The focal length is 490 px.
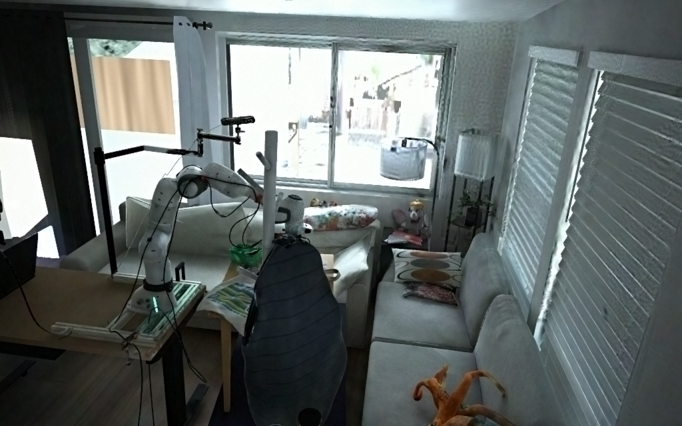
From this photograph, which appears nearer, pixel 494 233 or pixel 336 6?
pixel 336 6

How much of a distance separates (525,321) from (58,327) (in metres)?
2.10

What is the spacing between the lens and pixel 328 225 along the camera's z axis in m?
3.65

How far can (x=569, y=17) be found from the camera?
2310 mm

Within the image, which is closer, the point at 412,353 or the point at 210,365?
the point at 412,353

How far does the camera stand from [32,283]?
8.239 feet

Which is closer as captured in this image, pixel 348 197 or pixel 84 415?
pixel 84 415

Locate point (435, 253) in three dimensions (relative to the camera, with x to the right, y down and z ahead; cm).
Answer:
(64.8, 28.2, 336.1)

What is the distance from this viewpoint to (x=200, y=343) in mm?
3312

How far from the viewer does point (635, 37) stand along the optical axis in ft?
5.33

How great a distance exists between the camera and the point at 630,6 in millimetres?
1677

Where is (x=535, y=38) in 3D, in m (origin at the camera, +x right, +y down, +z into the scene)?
(1.147, -1.025, 2.876)

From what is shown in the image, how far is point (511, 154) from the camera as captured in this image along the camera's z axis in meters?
3.23

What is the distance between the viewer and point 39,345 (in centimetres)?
208.8

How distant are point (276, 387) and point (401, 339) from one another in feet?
4.24

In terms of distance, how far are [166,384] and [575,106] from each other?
2.30 m

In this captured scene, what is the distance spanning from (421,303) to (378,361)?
26.16 inches
